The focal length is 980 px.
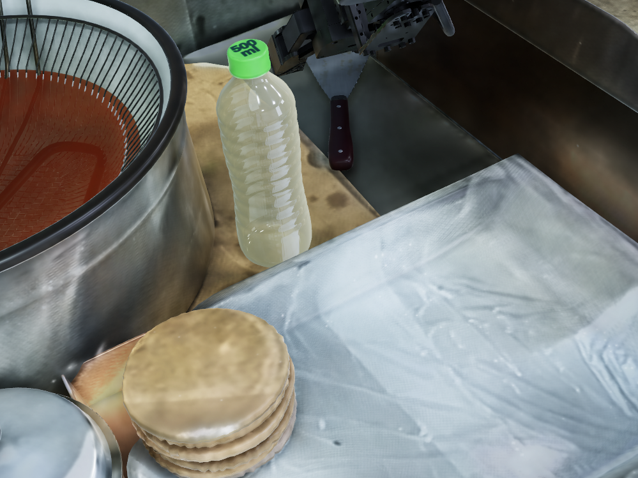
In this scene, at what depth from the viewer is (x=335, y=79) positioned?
1021mm

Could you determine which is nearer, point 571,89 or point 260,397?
point 260,397

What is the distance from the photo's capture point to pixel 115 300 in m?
0.712

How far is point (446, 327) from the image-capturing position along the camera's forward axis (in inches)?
29.63

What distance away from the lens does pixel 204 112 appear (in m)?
1.003

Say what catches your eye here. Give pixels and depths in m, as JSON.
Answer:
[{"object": "plastic bottle", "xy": [280, 208], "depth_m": 0.775}, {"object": "stacked patty", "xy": [180, 470], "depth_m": 0.660}]

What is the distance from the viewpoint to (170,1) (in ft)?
3.493

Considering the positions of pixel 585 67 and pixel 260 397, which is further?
pixel 585 67

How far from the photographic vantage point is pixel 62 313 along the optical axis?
0.682 metres

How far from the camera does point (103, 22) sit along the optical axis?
0.873 meters

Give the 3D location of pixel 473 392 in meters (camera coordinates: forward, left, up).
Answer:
(0.703, -0.111, -0.111)

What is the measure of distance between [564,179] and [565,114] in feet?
0.211

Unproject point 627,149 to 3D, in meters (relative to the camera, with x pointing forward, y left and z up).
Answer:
(0.739, -0.234, 0.068)

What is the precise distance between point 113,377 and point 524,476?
0.307 m

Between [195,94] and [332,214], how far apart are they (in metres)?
0.251

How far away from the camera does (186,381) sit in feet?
2.166

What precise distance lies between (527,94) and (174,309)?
1.135 feet

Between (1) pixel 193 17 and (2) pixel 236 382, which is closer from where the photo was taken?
(2) pixel 236 382
